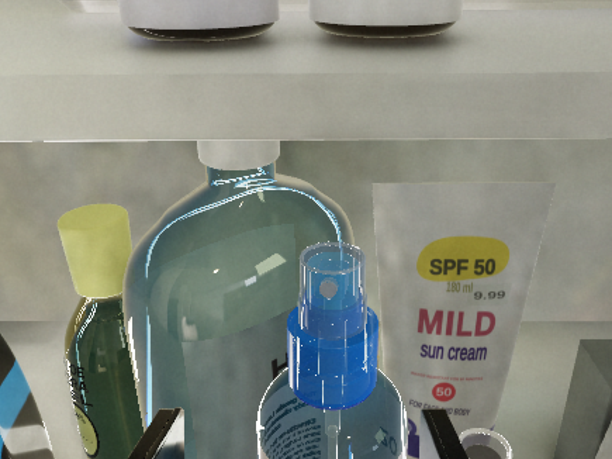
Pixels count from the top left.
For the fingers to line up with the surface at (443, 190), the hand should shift 0.06 m right.
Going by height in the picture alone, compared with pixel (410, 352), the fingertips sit lower.
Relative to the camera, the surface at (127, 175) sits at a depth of 0.42 m.
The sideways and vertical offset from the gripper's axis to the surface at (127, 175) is 0.14 m left and 0.08 m up.
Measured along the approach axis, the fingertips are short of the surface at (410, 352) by 0.09 m.
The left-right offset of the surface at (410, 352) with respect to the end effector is 0.05 m right.
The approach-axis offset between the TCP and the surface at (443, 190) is 0.08 m.
